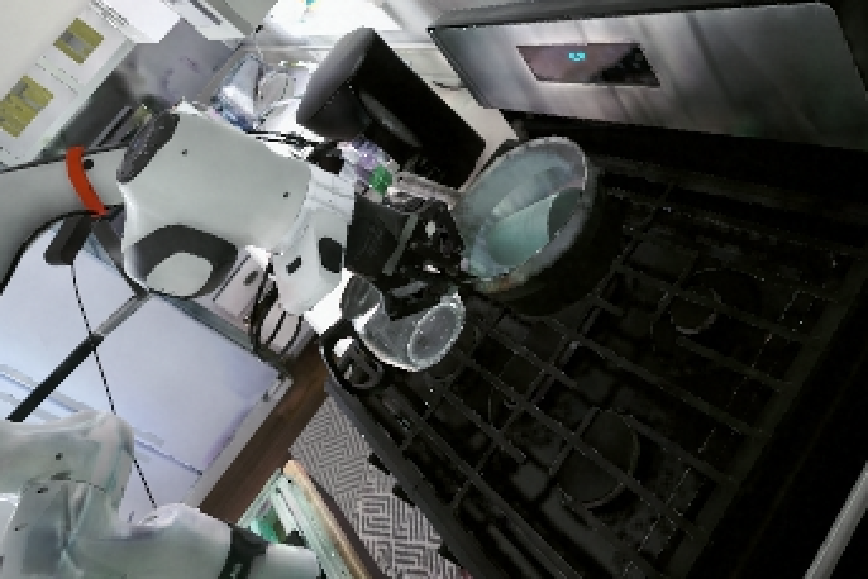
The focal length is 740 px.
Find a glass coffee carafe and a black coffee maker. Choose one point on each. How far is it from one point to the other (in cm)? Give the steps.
Glass coffee carafe: pixel (434, 337), depth ≈ 102.4 cm
Black coffee maker: pixel (396, 99), depth ≈ 132.3 cm
Difference across the image ≈ 37.6 cm
Depth difference = 132.3 - 102.4 = 29.9 cm
Total distance = √(difference across the image² + depth difference²) = √(37.6² + 29.9²) = 48.0 cm
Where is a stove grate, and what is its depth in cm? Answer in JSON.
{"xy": [396, 453], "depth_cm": 99.6}
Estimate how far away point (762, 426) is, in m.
0.67
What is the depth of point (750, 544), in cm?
64.8
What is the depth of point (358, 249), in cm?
66.4
